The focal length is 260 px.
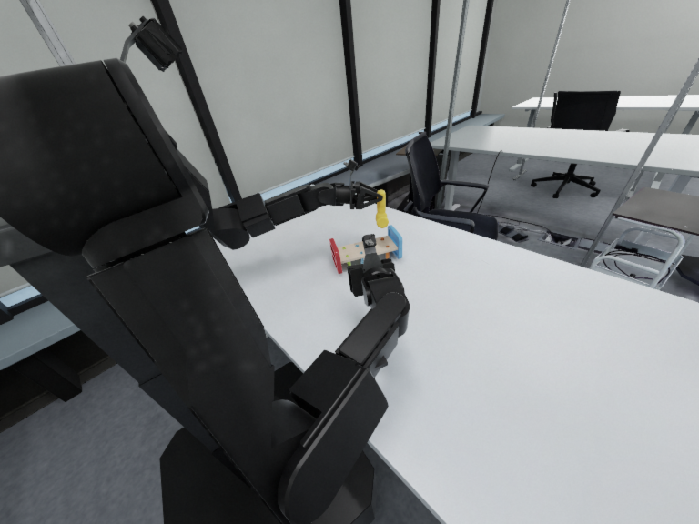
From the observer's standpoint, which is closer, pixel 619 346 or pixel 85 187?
pixel 85 187

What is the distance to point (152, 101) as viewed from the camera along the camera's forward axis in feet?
5.032

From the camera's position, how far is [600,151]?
5.220ft

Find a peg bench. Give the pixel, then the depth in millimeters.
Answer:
(348, 251), 919 millimeters

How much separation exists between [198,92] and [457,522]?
218.9cm

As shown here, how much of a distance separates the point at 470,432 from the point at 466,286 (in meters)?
0.413

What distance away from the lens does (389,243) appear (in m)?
0.933

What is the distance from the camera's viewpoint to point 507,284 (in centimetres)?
78.4

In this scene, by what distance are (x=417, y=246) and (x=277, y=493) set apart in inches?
33.38

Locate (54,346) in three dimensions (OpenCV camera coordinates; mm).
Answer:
(-1640, 467, 1461)

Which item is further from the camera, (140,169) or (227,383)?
(227,383)

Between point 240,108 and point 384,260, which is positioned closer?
point 384,260

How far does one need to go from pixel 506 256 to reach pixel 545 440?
57.1 cm

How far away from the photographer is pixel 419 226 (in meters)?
1.111

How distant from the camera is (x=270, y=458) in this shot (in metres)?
0.269

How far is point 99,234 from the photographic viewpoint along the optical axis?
0.190 meters

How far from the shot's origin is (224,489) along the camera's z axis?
85.6 cm

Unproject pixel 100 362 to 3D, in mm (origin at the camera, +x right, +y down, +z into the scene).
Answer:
(-1541, 623, 1629)
